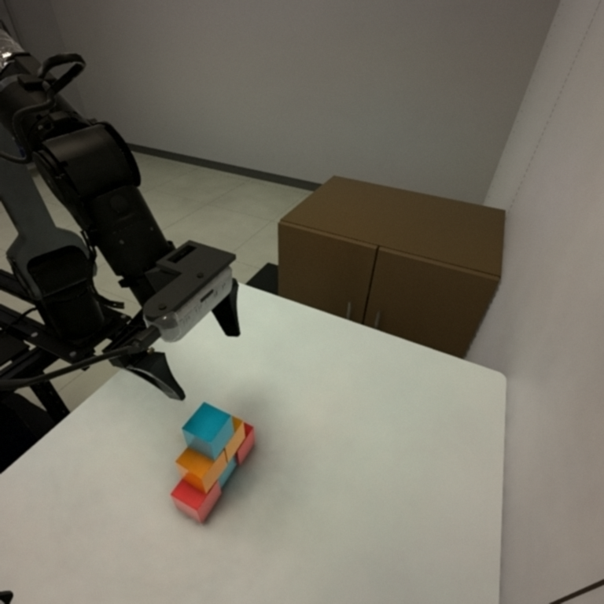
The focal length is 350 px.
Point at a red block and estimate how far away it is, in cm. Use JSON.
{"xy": [249, 443], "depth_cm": 48.9}
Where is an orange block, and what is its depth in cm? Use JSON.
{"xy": [241, 430], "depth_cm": 44.7}
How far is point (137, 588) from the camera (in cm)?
37.5
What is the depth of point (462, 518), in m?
0.439
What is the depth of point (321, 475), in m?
0.474
